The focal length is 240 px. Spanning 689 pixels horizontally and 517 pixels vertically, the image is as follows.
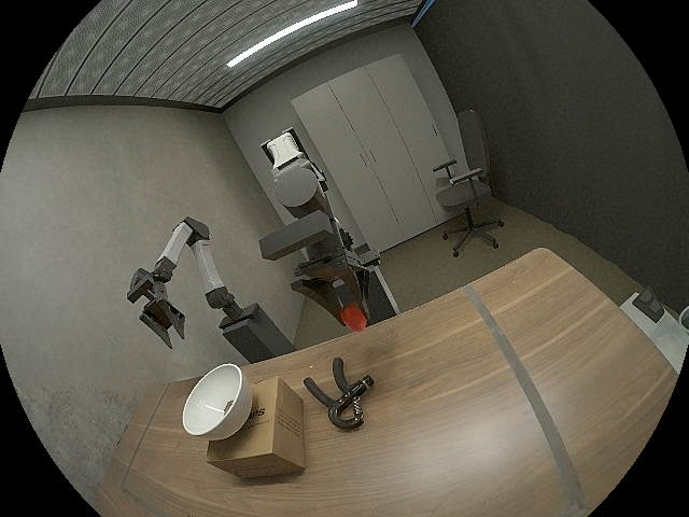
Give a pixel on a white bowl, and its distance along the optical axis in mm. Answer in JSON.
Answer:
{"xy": [213, 386], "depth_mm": 356}

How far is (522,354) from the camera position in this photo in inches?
11.01

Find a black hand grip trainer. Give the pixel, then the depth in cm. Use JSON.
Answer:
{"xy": [338, 404], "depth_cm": 35.5}

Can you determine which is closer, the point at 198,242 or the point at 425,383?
the point at 425,383

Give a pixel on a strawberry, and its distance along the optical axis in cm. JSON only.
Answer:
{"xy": [354, 318], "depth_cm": 36.3}

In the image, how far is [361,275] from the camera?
370 millimetres

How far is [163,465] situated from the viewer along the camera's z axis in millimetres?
339

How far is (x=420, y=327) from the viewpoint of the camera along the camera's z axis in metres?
0.44

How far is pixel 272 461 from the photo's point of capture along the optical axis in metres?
0.26

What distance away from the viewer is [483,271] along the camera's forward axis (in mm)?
1662

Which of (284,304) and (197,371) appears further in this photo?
(284,304)

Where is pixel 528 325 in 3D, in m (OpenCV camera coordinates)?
(0.301, 0.110, 0.312)

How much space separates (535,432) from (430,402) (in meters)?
0.17

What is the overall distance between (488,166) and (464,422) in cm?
186.3

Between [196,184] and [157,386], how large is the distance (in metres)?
1.51

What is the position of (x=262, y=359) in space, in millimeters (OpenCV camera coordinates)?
(-336, 411, 901)

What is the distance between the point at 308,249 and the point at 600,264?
75.12 inches

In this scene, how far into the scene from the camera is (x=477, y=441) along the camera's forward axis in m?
0.22

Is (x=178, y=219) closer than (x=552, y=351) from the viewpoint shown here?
No

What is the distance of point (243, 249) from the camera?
1.99 meters
